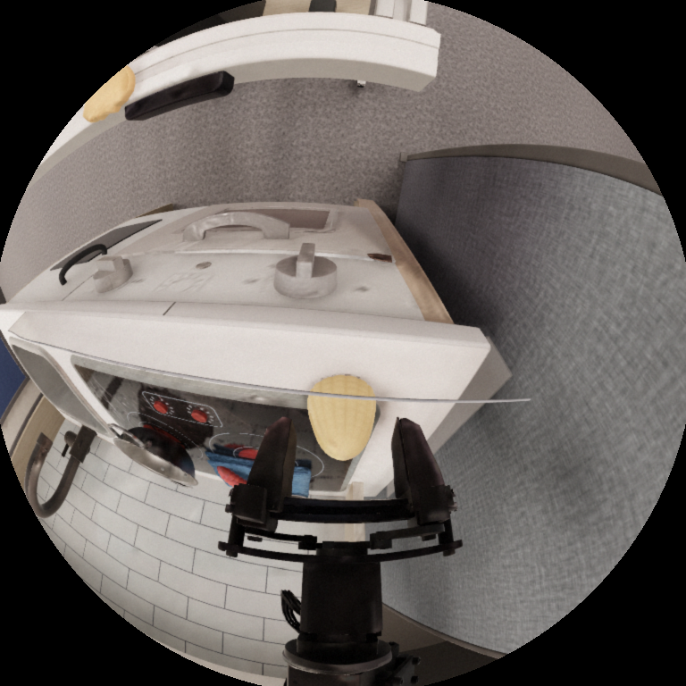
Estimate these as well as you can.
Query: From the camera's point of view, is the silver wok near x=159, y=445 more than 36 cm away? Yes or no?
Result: No
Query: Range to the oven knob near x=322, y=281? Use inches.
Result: About 5.4 in
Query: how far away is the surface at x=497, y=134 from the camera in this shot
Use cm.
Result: About 42.2 cm
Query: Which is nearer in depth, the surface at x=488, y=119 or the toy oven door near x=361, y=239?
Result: The toy oven door near x=361, y=239
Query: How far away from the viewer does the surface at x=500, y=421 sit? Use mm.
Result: About 185 mm
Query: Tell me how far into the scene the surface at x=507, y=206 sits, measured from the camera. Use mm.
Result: About 176 mm
